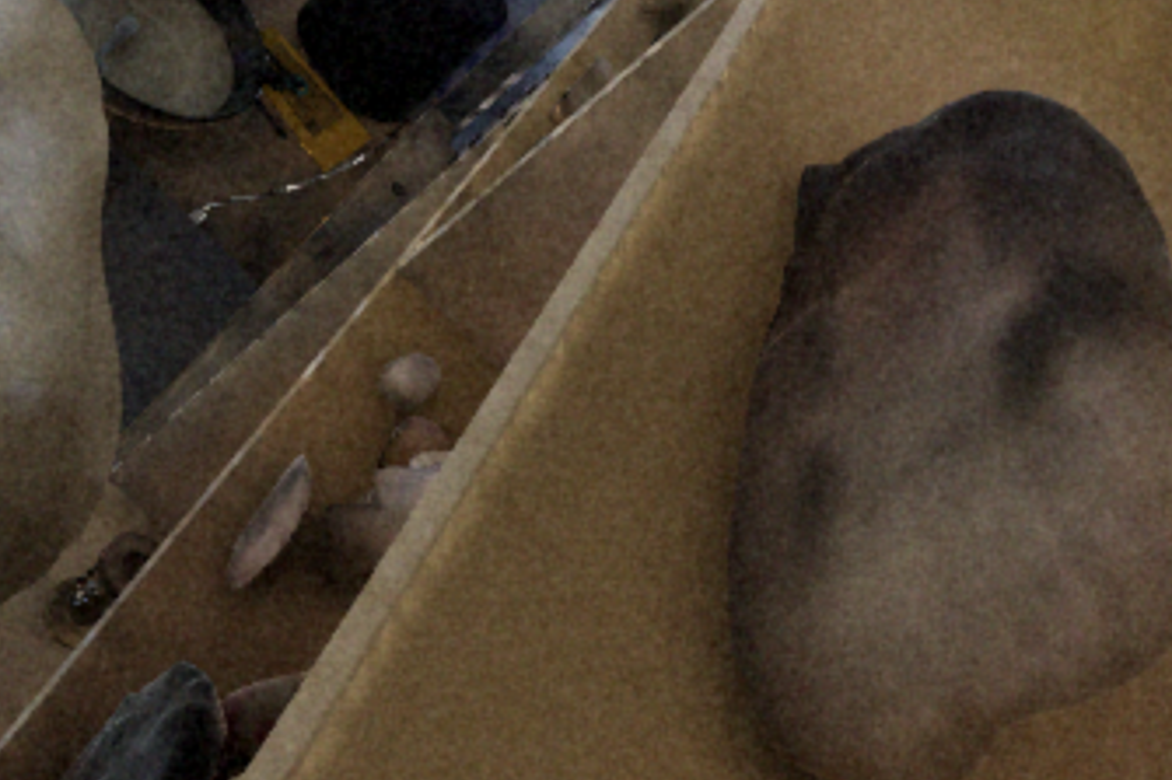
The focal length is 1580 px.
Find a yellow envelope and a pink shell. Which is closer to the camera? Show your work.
Yellow envelope: at (320, 110), depth: about 143.6 cm
Pink shell: at (278, 515), depth: about 51.2 cm
Comparison: 51.2 < 143.6
Closer: pink shell
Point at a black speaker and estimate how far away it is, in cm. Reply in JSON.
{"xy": [404, 15], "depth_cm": 139.5}
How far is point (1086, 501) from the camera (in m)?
0.183
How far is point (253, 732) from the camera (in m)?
0.413
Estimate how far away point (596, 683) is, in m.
0.206
